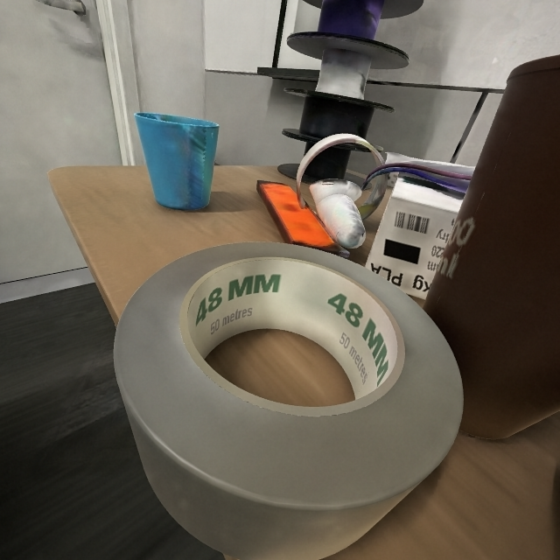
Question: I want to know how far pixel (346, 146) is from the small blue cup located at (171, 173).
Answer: 306 millimeters

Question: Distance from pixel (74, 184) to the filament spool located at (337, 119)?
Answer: 395 millimeters

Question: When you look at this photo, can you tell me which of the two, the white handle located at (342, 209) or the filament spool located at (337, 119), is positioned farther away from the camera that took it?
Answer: the filament spool

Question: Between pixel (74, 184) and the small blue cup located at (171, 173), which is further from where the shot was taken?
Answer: pixel (74, 184)

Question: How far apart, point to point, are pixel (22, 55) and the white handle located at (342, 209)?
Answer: 1314 millimeters

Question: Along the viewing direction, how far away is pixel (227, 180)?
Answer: 416 millimeters

